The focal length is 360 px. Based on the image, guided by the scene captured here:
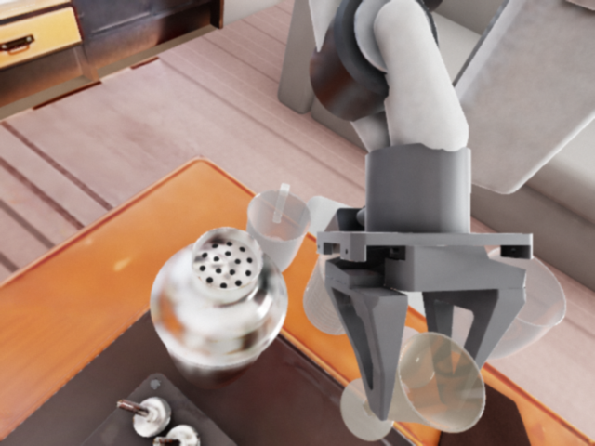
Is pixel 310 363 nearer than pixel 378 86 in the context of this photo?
No

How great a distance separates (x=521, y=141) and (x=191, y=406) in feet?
1.786

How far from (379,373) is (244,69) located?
1855 mm

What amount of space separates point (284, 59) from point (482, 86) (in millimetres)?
1186

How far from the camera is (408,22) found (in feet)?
0.515

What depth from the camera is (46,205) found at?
1138 millimetres

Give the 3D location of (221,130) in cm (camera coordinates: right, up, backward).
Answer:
(-32.1, 39.2, -150.5)

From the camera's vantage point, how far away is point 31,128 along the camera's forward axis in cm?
130.2

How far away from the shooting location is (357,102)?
0.628ft

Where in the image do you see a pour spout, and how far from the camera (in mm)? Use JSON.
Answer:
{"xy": [153, 419], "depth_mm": 268}

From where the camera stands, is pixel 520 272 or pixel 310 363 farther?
pixel 310 363

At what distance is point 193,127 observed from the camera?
1.480 meters

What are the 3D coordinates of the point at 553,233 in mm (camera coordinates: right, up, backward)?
(957, -40, -1327)

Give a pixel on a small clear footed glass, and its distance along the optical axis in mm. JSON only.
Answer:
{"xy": [422, 397], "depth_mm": 217}

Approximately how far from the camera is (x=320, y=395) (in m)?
0.377

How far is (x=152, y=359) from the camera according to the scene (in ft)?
1.199

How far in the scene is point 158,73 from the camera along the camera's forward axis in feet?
5.365

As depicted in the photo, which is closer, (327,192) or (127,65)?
(327,192)

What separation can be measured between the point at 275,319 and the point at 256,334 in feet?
0.058
